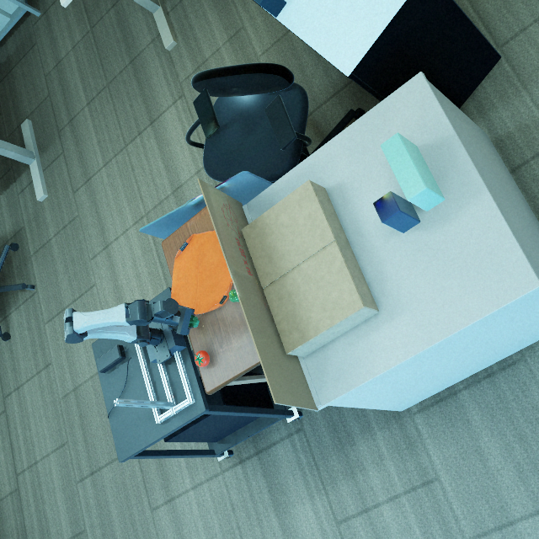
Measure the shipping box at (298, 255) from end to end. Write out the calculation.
Actual size ≈ 51.6 cm
Endpoints: (276, 204), (335, 337)
Size in the image = √((335 - 276)² + (337 - 204)²) = 145 px
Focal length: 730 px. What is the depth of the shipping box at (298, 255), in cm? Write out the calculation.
Distance from the camera = focal length × actual size / size in the image = 730 × 51.6 / 145 = 259.8 cm
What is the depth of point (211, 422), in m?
2.993
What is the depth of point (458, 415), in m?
2.785
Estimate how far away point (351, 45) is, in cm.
251.9
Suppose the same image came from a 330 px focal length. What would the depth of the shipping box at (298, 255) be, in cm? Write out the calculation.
Distance from the camera = focal length × actual size / size in the image = 330 × 51.6 / 145 = 117.4 cm
